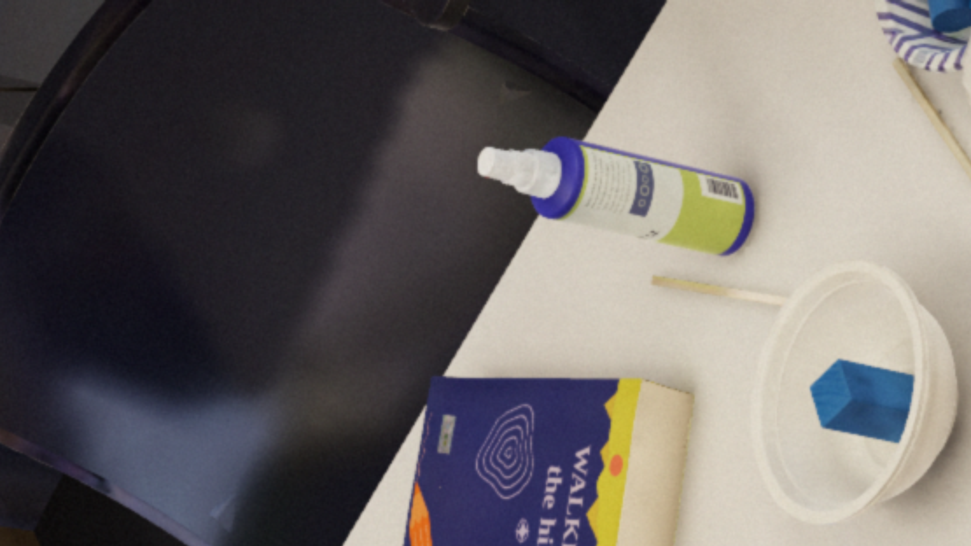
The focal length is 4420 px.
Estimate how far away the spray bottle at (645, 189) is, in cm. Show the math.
Actual span ≈ 5.0 cm
Edges: (635, 237), (653, 157)
Apparent span = √((653 − 635)² + (237 − 157)²) = 82 px
Distance = focal length × actual span ÷ apparent span = 4420 × 5.0 ÷ 82 = 269.5 cm
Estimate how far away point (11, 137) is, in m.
3.143
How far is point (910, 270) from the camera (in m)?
2.605
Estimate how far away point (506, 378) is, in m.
2.860
